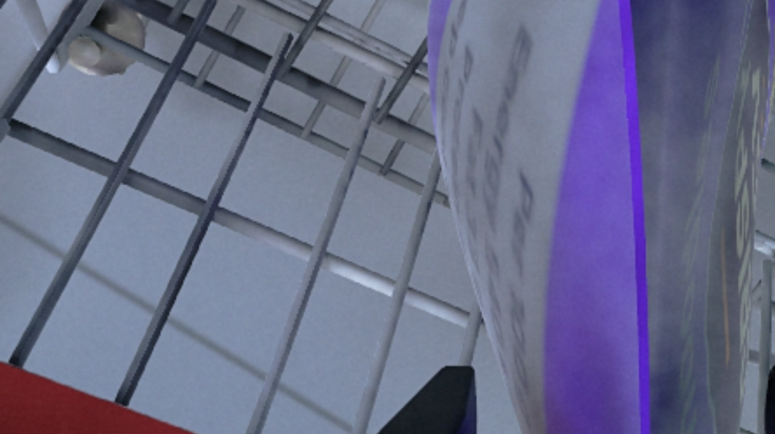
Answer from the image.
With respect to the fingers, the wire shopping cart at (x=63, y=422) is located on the left.
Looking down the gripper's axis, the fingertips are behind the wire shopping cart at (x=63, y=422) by 2.9in.
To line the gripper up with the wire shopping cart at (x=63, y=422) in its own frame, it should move 4.6in to the left and 3.1in down.
